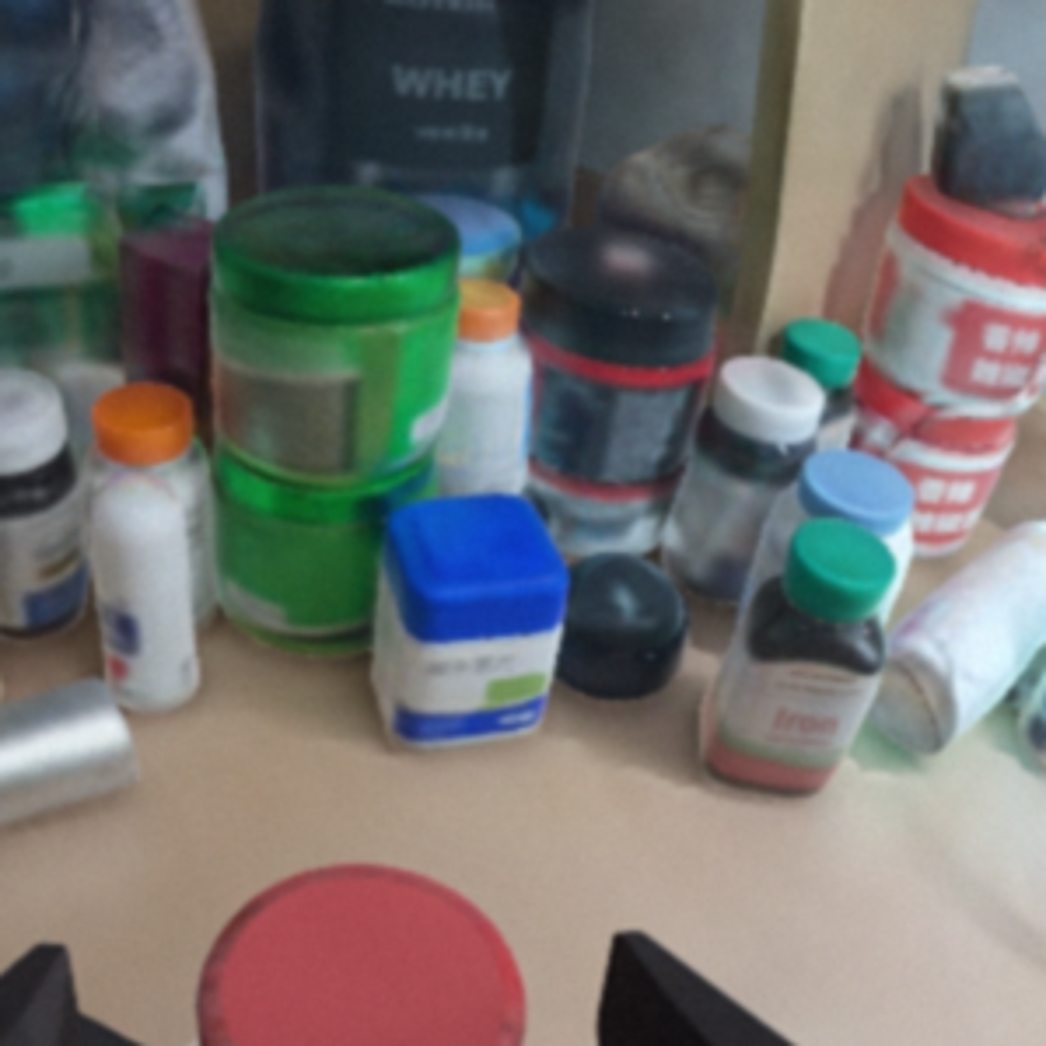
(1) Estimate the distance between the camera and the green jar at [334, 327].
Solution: 15.5 inches.
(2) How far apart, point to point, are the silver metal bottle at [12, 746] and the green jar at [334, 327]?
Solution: 7.5 inches.
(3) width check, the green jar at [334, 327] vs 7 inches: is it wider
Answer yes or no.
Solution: No.
